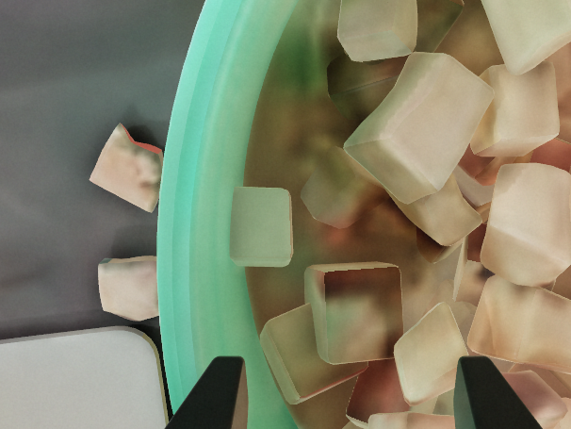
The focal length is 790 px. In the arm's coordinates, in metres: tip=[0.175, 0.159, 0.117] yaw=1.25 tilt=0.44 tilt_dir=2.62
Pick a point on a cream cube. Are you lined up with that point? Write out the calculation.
Cream cube: pixel (542, 7)
Where the gripper would land: (307, 218)
Error right in the image ≈ 0.046 m
Error up in the image ≈ 0.054 m
Image right, in the arm's axes = (cos(yaw), sin(yaw)) = (cos(1.25), sin(1.25)) = (0.315, 0.949)
Image up, in the arm's axes = (-sin(yaw), cos(yaw)) = (-0.949, 0.315)
Move = error right × image right + error up × image up = 0.046 × (0.315, 0.949) + 0.054 × (-0.949, 0.315) = (-0.037, 0.061) m
New position = tip + move = (0.175, 0.159) + (-0.037, 0.061) = (0.138, 0.220) m
Distance to move = √((-0.037)² + 0.061²) = 0.071 m
Lined up (within 0.02 m)? 0.071 ≥ 0.02, so no
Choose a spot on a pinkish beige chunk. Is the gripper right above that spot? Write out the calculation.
Pinkish beige chunk: pixel (135, 179)
Where the gripper would land: (307, 218)
Error right in the image ≈ -0.054 m
Error up in the image ≈ 0.001 m
Image right, in the arm's axes = (cos(yaw), sin(yaw)) = (cos(1.25), sin(1.25)) = (0.315, 0.949)
Image up, in the arm's axes = (-sin(yaw), cos(yaw)) = (-0.949, 0.315)
Move = error right × image right + error up × image up = -0.054 × (0.315, 0.949) + 0.001 × (-0.949, 0.315) = (-0.018, -0.051) m
New position = tip + move = (0.175, 0.159) + (-0.018, -0.051) = (0.157, 0.108) m
Distance to move = √((-0.018)² + (-0.051)²) = 0.054 m
Lined up (within 0.02 m)? 0.054 ≥ 0.02, so no
